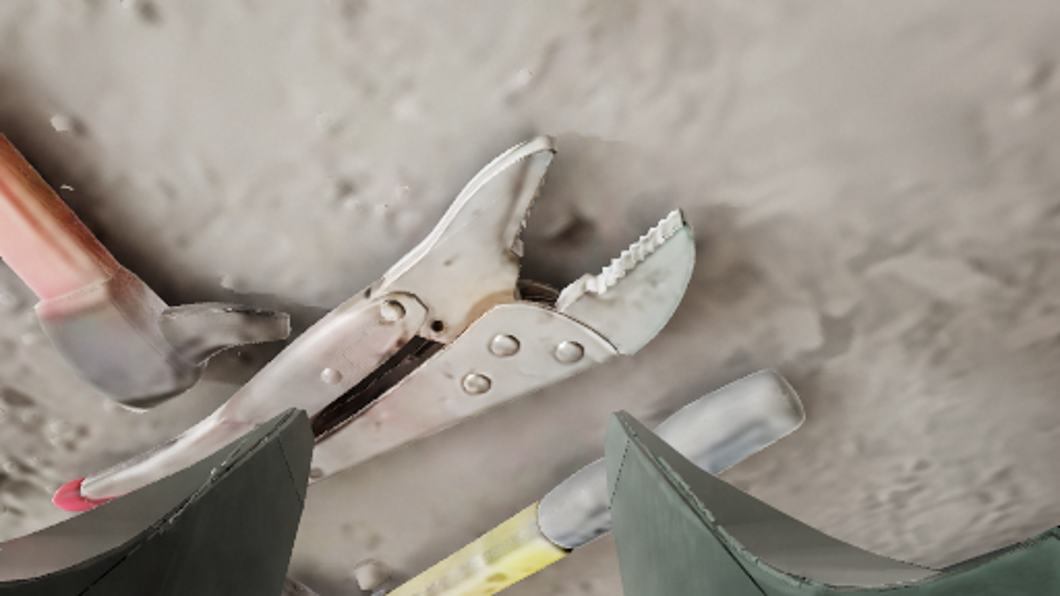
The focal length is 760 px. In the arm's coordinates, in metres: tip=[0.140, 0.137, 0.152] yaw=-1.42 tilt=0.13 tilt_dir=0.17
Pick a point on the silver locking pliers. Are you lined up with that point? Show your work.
Silver locking pliers: pixel (479, 325)
Where the gripper would land: (470, 219)
Gap right in the picture ≈ 0.002 m
Gap up in the picture ≈ -0.034 m
Picture right, in the arm's axes = (cos(yaw), sin(yaw)) = (cos(-1.42), sin(-1.42)) = (0.150, -0.989)
Picture up, in the arm's axes = (-sin(yaw), cos(yaw)) = (0.989, 0.150)
Move = gap right × picture right + gap up × picture up = 0.002 × (0.150, -0.989) + (-0.034) × (0.989, 0.150) = (-0.033, -0.007) m
Target = tip + move = (0.140, 0.137) + (-0.033, -0.007) = (0.107, 0.130) m
Distance to move = √((-0.033)² + (-0.007)²) = 0.034 m
Lined up (within 0.02 m)? 0.034 ≥ 0.02, so no
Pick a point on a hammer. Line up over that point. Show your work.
Hammer: pixel (104, 303)
Where the gripper would land: (470, 219)
Gap right in the picture ≈ -0.097 m
Gap up in the picture ≈ -0.028 m
Picture right, in the arm's axes = (cos(yaw), sin(yaw)) = (cos(-1.42), sin(-1.42)) = (0.150, -0.989)
Picture up, in the arm's axes = (-sin(yaw), cos(yaw)) = (0.989, 0.150)
Move = gap right × picture right + gap up × picture up = -0.097 × (0.150, -0.989) + (-0.028) × (0.989, 0.150) = (-0.042, 0.092) m
Target = tip + move = (0.140, 0.137) + (-0.042, 0.092) = (0.098, 0.229) m
Distance to move = √((-0.042)² + 0.092²) = 0.101 m
Lined up before the move (within 0.02 m)? 0.101 ≥ 0.02, so no
